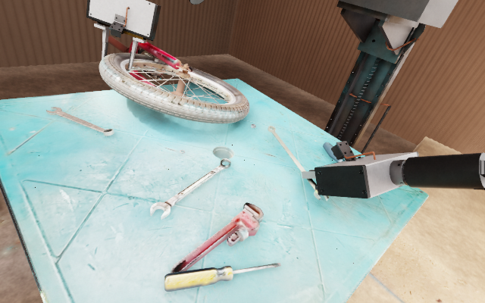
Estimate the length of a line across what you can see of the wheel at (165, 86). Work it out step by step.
Physical span ≈ 36.7 cm
Opposite edges: (99, 69), (249, 109)
Span in pixels = √((249 − 99)² + (109 − 69)²) = 155 px
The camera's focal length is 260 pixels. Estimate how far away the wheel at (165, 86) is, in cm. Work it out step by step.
Distance = focal length × physical span / span in pixels = 260 × 36.7 / 155 = 61.6 cm
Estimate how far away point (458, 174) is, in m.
0.297
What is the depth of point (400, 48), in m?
0.799
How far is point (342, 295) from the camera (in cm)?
38.5
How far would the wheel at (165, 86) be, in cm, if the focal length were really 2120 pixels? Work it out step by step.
Distance = focal length × physical span / span in pixels = 2120 × 36.7 / 155 = 502.0 cm
